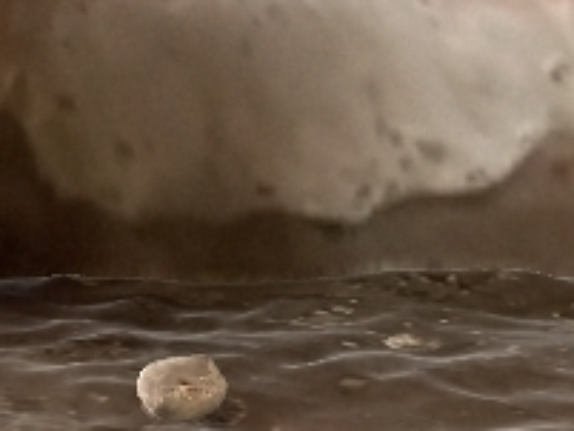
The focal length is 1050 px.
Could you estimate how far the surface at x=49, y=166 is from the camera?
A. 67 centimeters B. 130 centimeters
A. 67 centimeters

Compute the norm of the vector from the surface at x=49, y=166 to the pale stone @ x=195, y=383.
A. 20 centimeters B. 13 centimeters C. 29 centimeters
C. 29 centimeters

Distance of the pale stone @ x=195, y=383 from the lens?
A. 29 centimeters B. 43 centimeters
B. 43 centimeters

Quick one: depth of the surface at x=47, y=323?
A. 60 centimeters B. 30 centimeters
A. 60 centimeters

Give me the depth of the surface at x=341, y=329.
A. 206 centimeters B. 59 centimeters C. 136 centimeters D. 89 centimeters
B. 59 centimeters

